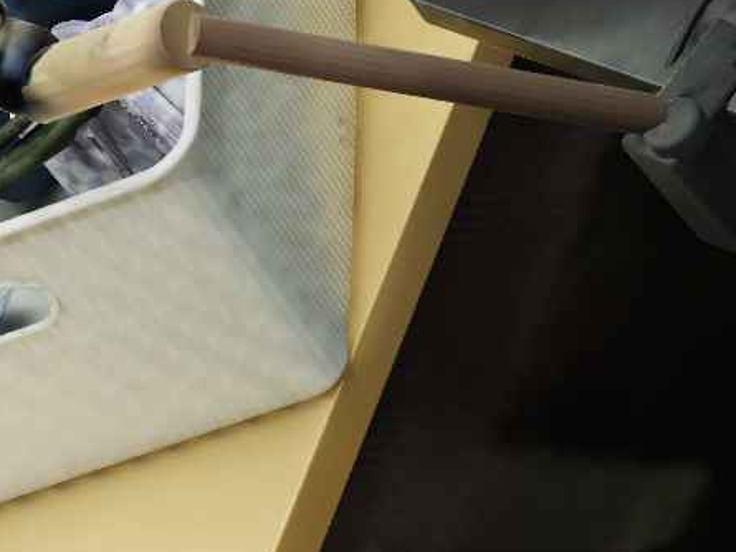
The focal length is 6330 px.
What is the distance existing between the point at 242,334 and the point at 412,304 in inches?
4.45

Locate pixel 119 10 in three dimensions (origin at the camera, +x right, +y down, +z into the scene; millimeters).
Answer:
(-109, -117, 2786)

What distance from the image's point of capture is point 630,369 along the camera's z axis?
3.779 m

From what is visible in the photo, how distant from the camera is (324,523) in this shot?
8.914 feet

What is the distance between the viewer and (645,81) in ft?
8.661

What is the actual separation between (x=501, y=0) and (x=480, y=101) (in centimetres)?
16.0

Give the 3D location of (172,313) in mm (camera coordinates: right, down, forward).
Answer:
(-83, 16, 2687)

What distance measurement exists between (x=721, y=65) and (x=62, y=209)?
0.280 metres

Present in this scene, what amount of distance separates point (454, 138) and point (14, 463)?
24.7 centimetres

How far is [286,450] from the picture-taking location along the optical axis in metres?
2.721

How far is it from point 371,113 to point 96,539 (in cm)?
24.3

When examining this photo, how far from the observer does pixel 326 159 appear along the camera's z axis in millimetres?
2782

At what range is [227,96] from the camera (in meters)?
2.687

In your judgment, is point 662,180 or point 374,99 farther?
point 374,99

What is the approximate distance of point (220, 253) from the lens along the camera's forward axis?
2.661 meters

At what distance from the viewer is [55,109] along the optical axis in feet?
8.455

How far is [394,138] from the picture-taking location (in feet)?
9.256

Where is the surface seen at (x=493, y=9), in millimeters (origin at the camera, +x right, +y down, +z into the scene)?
(54, -114, 2714)

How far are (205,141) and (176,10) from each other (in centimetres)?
14.0
